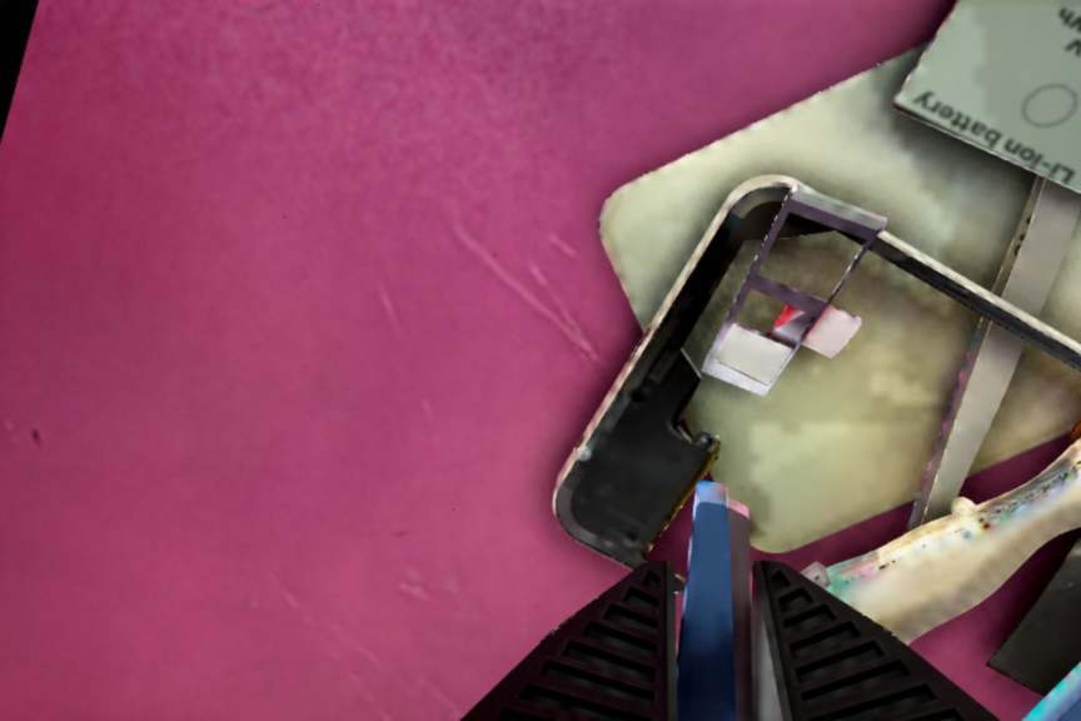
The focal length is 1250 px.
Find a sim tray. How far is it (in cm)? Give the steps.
Pixel: (736, 347)
Edge pixels: (748, 272), (860, 327)
Size in pixels = √((860 - 748)² + (327 - 272)²) = 125 px
Real size ≈ 2.2 cm
Distance from the camera = focal length × real size / size in pixels = 1250 × 2.2 / 125 = 22.0 cm
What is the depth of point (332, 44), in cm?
20.9
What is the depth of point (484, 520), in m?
0.234
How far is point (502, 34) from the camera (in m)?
0.209
